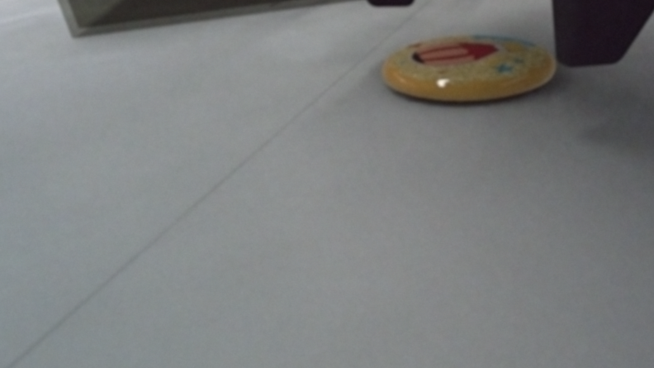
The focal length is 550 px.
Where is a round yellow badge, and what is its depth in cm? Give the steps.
Pixel: (496, 63)
Opposite edges: (383, 67), (554, 67)
Size in pixels = 554 − 383 = 171 px
True size ≈ 4.2 cm
Distance from the camera = focal length × true size / size in pixels = 550 × 4.2 / 171 = 13.5 cm
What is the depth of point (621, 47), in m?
0.102
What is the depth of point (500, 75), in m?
0.126
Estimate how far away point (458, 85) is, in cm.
12.5
